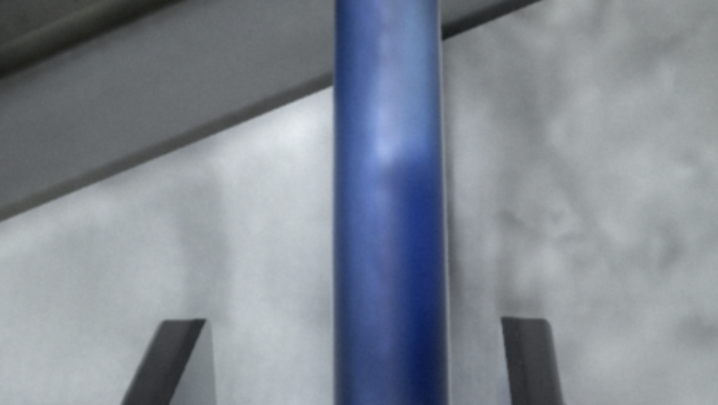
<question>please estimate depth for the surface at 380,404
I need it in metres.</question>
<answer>Somewhere near 0.164 metres.</answer>
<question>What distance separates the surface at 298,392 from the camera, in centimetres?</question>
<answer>It's roughly 18.6 centimetres from the lens.</answer>
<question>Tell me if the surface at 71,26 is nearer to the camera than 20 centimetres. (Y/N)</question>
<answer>N.</answer>
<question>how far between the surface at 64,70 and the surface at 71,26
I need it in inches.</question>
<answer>Straight line: 3.2 inches.</answer>
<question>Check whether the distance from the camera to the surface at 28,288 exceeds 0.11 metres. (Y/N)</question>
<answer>Y.</answer>
